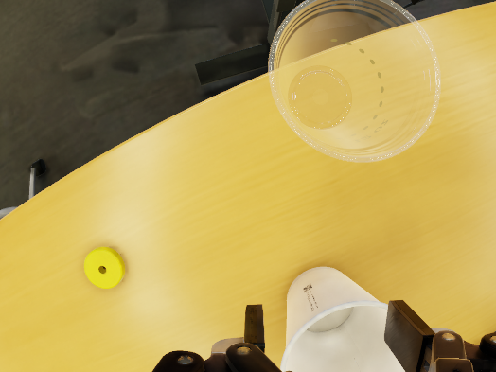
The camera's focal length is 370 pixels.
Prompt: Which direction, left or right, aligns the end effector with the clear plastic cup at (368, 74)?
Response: right

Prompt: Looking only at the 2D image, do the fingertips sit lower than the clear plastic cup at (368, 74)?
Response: yes

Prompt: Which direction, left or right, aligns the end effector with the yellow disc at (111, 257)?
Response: left

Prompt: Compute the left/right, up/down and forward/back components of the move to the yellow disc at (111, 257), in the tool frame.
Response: 0.153 m left / 0.010 m down / 0.132 m forward

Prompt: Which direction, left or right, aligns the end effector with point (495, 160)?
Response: right

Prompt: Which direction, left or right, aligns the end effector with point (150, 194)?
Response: left

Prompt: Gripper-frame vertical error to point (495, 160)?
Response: 0.077 m up

